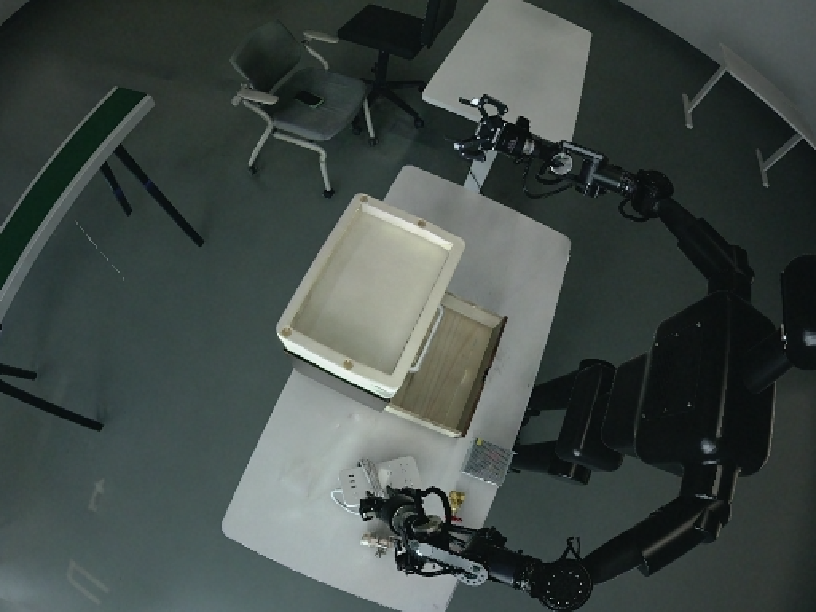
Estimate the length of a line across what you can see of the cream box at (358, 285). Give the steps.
Physical span ≈ 25.1 cm
Endpoints: (312, 262), (430, 321)
Span in the image = √((430 - 312)² + (321 - 262)²) = 132 px
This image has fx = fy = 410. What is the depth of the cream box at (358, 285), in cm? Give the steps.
Distance from the camera = focal length × physical span / span in the image = 410 × 25.1 / 132 = 78.0 cm
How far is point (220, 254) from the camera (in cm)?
187.2
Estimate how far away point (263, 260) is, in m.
1.892
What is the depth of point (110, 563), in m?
1.280
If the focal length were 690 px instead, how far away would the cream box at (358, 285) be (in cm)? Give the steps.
Distance from the camera = focal length × physical span / span in the image = 690 × 25.1 / 132 = 131.2 cm
